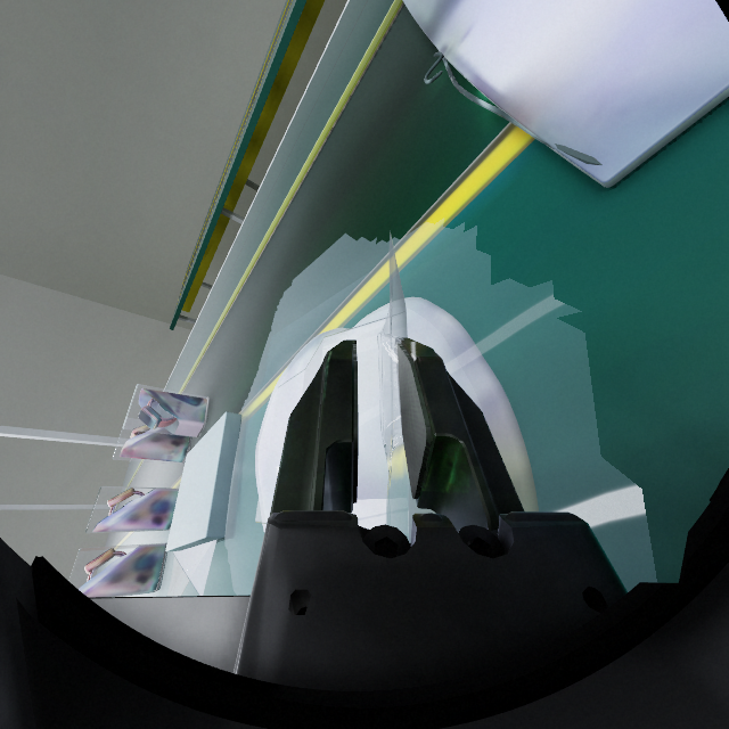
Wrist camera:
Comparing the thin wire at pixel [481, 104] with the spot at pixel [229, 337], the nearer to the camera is the thin wire at pixel [481, 104].
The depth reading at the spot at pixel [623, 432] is 10 centimetres.
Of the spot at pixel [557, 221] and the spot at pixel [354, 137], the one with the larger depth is the spot at pixel [354, 137].
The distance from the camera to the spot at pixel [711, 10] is 10 centimetres.
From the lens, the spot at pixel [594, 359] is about 11 centimetres away.
